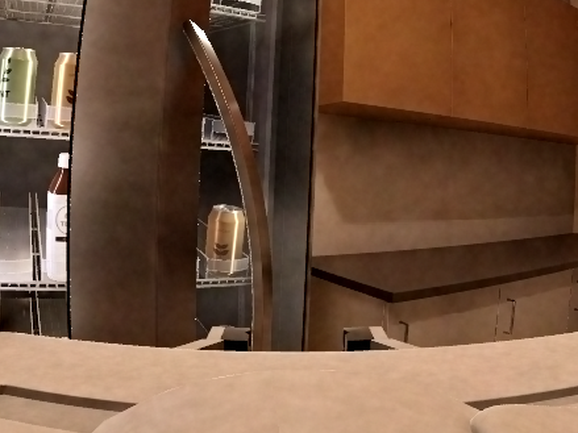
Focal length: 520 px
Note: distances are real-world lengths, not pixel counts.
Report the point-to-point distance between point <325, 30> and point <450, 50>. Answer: Approximately 51.3 cm.
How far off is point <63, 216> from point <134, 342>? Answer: Around 59.1 cm.
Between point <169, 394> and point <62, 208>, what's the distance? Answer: Just about 75.9 cm.
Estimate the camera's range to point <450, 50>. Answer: 183.2 cm.
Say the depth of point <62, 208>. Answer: Close to 74.8 cm.
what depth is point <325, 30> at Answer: 169.0 cm, roughly.
